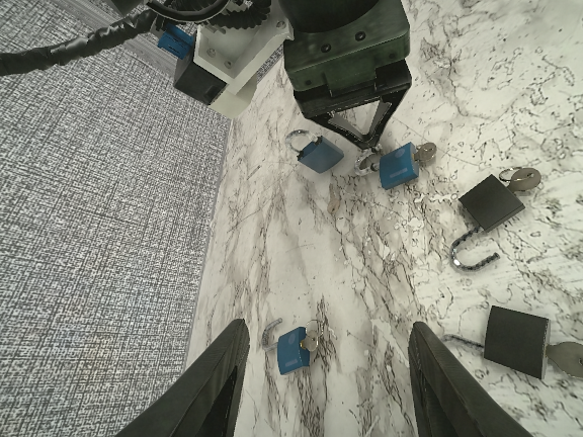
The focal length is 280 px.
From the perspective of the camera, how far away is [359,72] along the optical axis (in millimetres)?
147

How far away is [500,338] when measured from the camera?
15.2 cm

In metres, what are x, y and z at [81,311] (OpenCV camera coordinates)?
(-0.318, 0.143, 0.484)

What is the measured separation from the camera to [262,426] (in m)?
0.303

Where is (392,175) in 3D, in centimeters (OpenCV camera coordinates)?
(9.7, -4.1, 25.6)

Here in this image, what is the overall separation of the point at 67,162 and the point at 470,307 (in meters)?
0.649

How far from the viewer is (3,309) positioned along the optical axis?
436 mm

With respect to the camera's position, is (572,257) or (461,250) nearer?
(572,257)

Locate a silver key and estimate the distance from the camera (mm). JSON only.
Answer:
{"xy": [560, 352], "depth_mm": 134}

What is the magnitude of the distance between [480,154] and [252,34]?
187 mm

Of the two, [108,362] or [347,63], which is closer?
[347,63]

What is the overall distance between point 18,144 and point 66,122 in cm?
8.4

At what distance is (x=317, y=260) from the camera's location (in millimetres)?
322

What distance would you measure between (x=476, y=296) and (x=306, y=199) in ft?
0.782

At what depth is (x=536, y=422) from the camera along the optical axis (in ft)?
0.453

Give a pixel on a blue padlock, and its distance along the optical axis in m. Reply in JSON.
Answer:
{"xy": [401, 164], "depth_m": 0.250}

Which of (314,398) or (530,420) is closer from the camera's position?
(530,420)

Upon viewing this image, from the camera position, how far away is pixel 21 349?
0.431 m

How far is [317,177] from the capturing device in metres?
0.377
